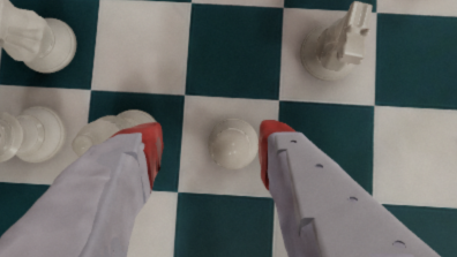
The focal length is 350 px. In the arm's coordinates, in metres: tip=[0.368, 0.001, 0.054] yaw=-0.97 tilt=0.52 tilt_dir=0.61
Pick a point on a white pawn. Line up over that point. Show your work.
White pawn: at (232, 142)
Going straight down, the gripper lands at: (220, 127)
Offset right in the picture ~ 0.006 m
Offset up in the picture ~ -0.004 m
Picture right, in the arm's axes = (cos(yaw), sin(yaw)) = (cos(-0.97), sin(-0.97)) = (0.565, -0.825)
Picture up, in the arm's axes = (-sin(yaw), cos(yaw)) = (0.825, 0.565)
Move = offset right * picture right + offset up * picture up = 0.006 * (0.565, -0.825) + (-0.004) * (0.825, 0.565) = (0.000, -0.007) m
Goal = tip + move = (0.368, 0.001) + (0.000, -0.007) = (0.368, -0.006) m
Distance to move = sqrt(0.000**2 + (-0.007)**2) = 0.007 m
Lined up already (within 0.02 m)? 0.007 < 0.02, so yes
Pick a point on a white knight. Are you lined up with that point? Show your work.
White knight: at (330, 59)
Going straight down, the gripper lands at: (220, 127)
Offset right in the picture ~ 0.039 m
Offset up in the picture ~ 0.024 m
Picture right, in the arm's axes = (cos(yaw), sin(yaw)) = (cos(-0.97), sin(-0.97)) = (0.565, -0.825)
Picture up, in the arm's axes = (-sin(yaw), cos(yaw)) = (0.825, 0.565)
Move = offset right * picture right + offset up * picture up = 0.039 * (0.565, -0.825) + 0.024 * (0.825, 0.565) = (0.042, -0.019) m
Goal = tip + move = (0.368, 0.001) + (0.042, -0.019) = (0.410, -0.018) m
Distance to move = sqrt(0.042**2 + (-0.019)**2) = 0.046 m
Lined up (within 0.02 m)? 0.046 >= 0.02, so no
